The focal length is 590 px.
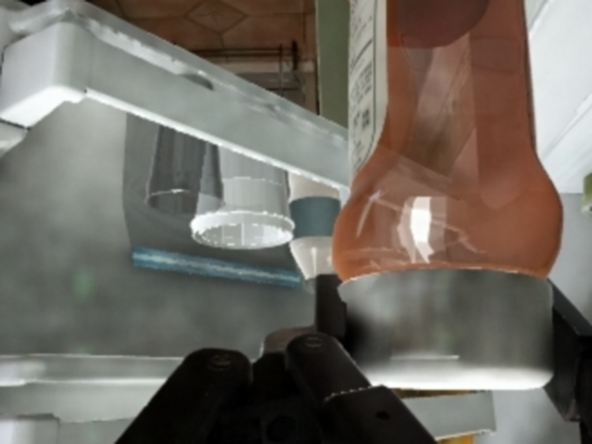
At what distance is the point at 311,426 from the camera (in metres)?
0.118

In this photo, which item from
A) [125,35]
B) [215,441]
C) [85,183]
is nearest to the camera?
[215,441]

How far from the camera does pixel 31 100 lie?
38.3 cm

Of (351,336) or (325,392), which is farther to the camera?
(351,336)

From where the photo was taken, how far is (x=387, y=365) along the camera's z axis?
0.127 m

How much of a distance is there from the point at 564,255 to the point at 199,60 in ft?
2.141

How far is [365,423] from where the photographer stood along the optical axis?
0.089 m

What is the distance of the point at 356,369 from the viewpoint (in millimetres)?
111

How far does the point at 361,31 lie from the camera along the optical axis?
15.5 cm

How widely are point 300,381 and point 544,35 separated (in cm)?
47.7

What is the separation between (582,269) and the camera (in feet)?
2.852

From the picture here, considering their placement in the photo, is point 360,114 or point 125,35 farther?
point 125,35

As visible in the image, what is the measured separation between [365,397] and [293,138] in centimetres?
44.7

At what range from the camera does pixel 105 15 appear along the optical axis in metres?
0.427

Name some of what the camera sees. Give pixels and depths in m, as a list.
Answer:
- translucent tub (215, 235): 0.561 m

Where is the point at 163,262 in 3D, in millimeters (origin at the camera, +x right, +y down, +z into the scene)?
(-115, 35, 517)

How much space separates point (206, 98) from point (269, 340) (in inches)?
14.05

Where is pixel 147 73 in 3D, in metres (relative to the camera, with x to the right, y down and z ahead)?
(-0.106, -0.107, 0.422)
